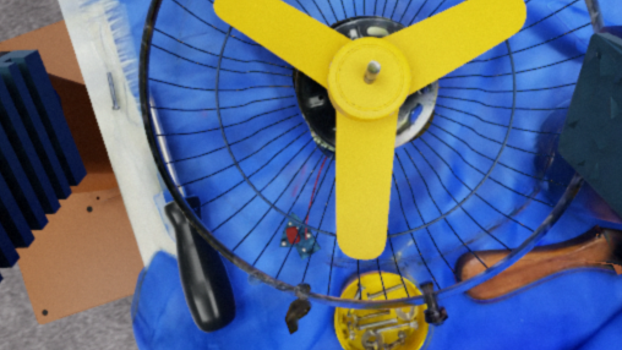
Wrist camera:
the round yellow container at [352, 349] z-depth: 13.6 inches
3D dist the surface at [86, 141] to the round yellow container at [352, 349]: 17.7 inches
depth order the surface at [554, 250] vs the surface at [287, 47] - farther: the surface at [554, 250]
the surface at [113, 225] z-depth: 33.5 inches
